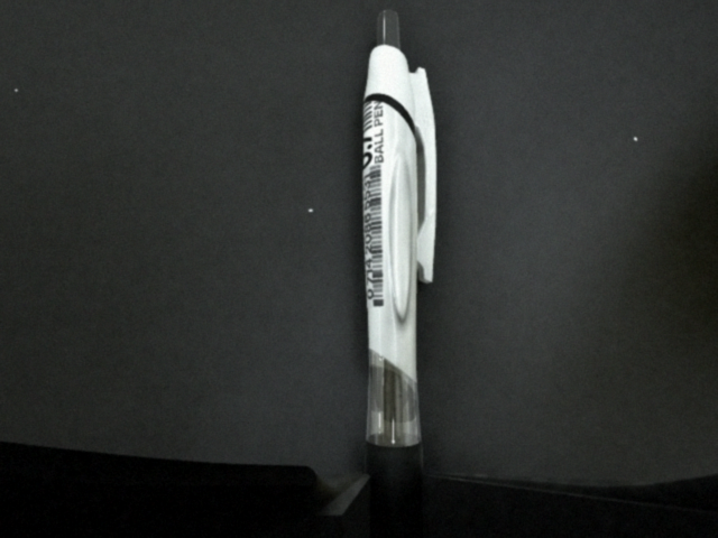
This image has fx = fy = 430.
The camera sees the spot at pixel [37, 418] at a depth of 3.3 in.
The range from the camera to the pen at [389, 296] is 3.0 in.
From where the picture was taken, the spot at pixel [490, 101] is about 3.7 in away.
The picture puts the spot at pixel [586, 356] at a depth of 3.4 in.
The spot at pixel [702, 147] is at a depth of 3.6 in.
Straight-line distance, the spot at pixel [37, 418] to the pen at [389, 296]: 2.9 in.
